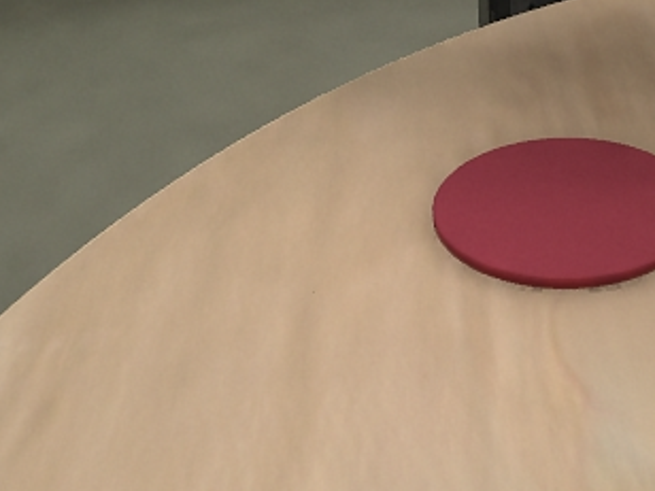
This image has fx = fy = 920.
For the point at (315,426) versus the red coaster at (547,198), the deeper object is the red coaster at (547,198).
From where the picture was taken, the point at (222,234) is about 13.5 inches away.
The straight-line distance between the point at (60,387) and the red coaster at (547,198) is 6.8 inches.
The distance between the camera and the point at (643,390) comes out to 9.7 inches.
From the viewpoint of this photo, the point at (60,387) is 11.1 inches away.
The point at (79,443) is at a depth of 10.3 inches.
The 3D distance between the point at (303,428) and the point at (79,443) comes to 2.5 inches.
